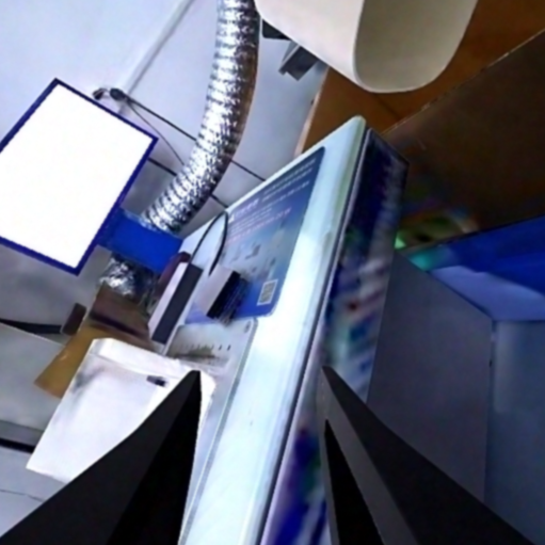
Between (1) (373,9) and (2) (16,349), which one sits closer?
(1) (373,9)

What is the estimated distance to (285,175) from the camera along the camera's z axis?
0.553 metres

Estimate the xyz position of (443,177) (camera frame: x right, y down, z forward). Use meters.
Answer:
(0.274, -0.153, 0.564)

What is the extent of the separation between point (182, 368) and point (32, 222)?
63.0cm

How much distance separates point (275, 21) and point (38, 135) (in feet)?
2.568

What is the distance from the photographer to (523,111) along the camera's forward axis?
436 millimetres

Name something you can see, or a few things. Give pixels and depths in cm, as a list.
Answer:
- long narrow block (179, 285): 67.5 cm
- monitor (77, 191): 85.2 cm
- silver duct hose (195, 185): 96.0 cm
- small black box (213, 295): 46.7 cm
- blue printed sheet (266, 228): 51.6 cm

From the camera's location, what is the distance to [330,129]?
2.818 ft

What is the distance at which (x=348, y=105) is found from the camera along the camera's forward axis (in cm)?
92.4

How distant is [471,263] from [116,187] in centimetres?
82.5

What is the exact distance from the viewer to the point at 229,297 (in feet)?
1.526

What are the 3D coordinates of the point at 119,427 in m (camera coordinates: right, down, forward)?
(-0.202, 0.204, 0.493)

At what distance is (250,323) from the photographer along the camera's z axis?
0.411m

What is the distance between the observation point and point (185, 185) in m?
0.963

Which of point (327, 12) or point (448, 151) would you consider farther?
point (448, 151)

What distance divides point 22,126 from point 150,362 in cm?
77.2

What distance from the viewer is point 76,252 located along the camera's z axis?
0.825 meters

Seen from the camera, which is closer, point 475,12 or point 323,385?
point 323,385
